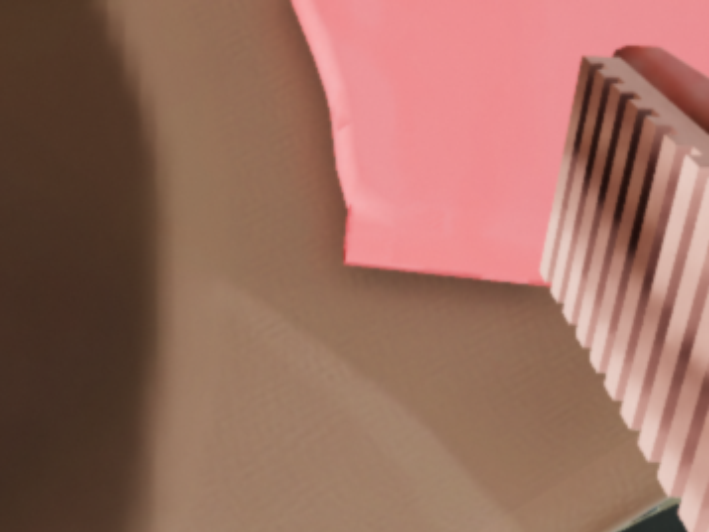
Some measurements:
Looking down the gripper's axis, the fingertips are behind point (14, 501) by 0.108 meters.
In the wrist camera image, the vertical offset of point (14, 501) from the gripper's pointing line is 0.118 meters down.
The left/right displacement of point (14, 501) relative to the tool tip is 0.042 meters left.
